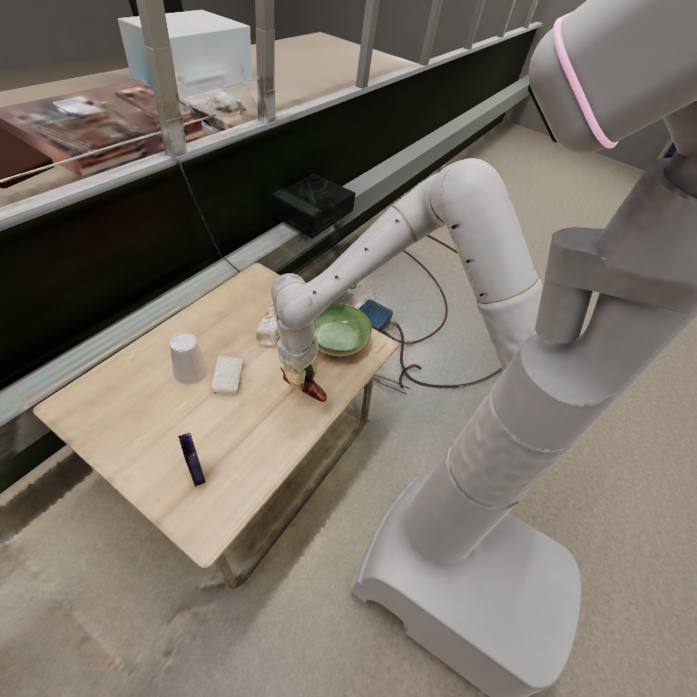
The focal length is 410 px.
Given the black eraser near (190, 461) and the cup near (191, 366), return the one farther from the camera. cup
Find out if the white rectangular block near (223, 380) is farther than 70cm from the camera yes
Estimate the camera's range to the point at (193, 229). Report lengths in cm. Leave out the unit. 140.7
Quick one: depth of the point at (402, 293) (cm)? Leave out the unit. 216.4
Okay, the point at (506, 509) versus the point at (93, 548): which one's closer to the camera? point at (506, 509)
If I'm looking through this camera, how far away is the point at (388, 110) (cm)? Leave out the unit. 212.8
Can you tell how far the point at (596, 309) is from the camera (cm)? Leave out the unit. 48.0
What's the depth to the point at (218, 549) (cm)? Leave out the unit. 84.3
